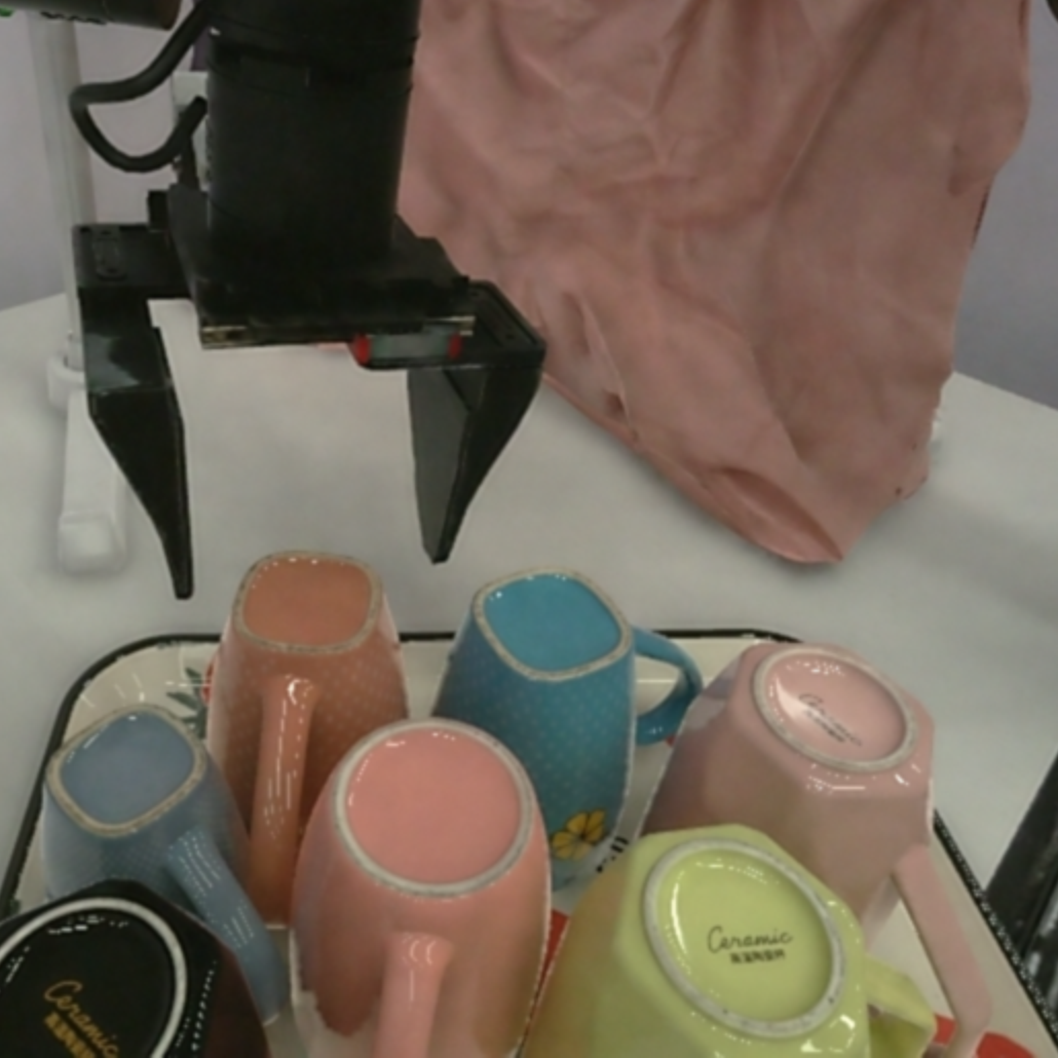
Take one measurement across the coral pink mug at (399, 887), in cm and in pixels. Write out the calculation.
Actual size ≈ 7.3 cm
Edges: (294, 887), (550, 887)
Size in the image = 550 - 294 = 256 px
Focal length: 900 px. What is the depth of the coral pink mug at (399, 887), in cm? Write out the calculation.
Depth = focal length × actual size / size in the image = 900 × 7.3 / 256 = 25.7 cm
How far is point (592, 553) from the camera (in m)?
0.502
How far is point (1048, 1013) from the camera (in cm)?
29.8
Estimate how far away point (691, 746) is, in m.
0.290
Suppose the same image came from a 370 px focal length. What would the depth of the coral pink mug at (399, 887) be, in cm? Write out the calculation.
Depth = focal length × actual size / size in the image = 370 × 7.3 / 256 = 10.6 cm
